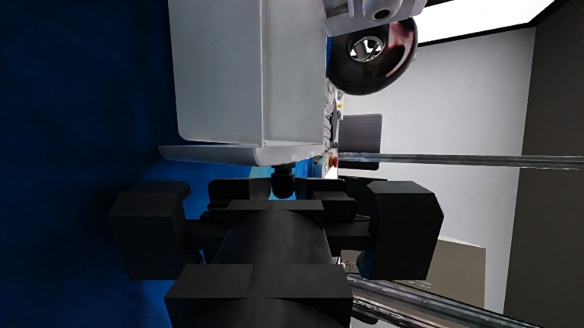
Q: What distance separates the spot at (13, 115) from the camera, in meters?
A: About 0.079m from the camera.
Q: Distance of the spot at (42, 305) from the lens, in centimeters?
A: 8.8cm from the camera.
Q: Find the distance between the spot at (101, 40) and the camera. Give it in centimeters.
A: 10.1cm or so.
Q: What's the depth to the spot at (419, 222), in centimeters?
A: 8.9cm, roughly.
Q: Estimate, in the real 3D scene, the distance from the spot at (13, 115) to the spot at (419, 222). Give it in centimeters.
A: Approximately 20.5cm.
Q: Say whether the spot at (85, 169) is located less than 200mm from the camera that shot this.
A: yes
